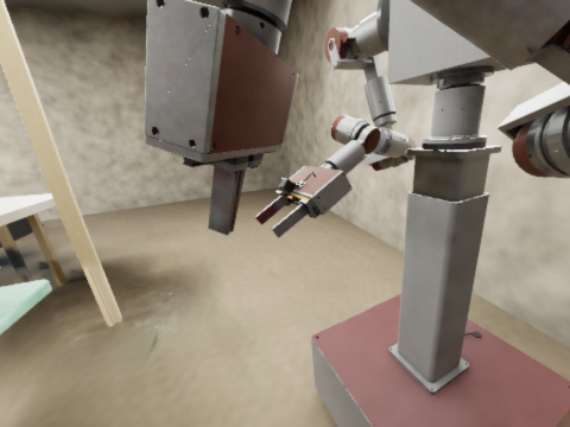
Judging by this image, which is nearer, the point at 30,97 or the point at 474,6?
the point at 474,6

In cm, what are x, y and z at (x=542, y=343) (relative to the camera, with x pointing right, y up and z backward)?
(125.9, -63.2, -105.3)

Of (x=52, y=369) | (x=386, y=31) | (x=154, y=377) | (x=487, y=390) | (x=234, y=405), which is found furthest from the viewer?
(x=52, y=369)

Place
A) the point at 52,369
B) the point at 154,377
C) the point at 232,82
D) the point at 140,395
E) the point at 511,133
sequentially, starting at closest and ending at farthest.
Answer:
1. the point at 232,82
2. the point at 511,133
3. the point at 140,395
4. the point at 154,377
5. the point at 52,369

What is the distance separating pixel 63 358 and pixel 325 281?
1.51 m

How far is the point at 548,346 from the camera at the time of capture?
3.386ft

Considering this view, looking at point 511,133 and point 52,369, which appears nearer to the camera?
point 511,133

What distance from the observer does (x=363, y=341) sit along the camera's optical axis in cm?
87.4

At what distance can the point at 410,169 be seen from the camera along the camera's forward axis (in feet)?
5.87

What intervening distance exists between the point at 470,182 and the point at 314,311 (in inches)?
47.33

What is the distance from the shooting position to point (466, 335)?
0.82 m

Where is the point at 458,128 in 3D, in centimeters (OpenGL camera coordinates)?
(39.0, 18.7, -50.1)

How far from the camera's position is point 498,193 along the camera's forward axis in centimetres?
120.9

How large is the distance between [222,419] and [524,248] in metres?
1.60

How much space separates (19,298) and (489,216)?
1874 millimetres

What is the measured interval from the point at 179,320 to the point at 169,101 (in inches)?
66.34

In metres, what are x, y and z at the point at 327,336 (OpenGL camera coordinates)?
(0.175, -0.468, -0.921)

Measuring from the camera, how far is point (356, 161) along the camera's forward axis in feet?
1.71

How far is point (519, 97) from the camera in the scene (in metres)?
1.05

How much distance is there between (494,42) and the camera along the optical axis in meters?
0.15

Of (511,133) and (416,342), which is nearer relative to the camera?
(511,133)

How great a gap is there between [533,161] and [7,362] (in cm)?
223.8

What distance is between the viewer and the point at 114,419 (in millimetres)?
1069
